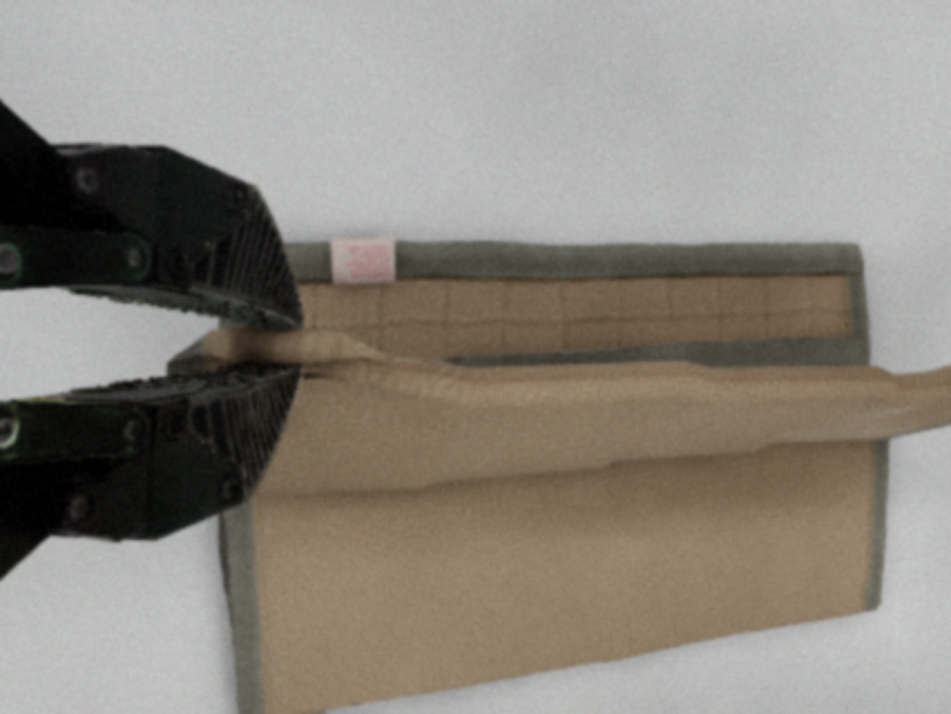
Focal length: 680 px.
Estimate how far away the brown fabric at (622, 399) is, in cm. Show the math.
Real span: about 20.7 cm
Endpoints: (595, 245), (666, 648)
Span in the image = sqrt((666 - 595)^2 + (648 - 245)^2) = 409 px
Depth = focal length * real span / span in the image = 680 * 20.7 / 409 = 34.4 cm
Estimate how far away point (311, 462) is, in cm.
25.0
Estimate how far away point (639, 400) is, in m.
0.235
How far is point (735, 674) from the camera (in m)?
0.372
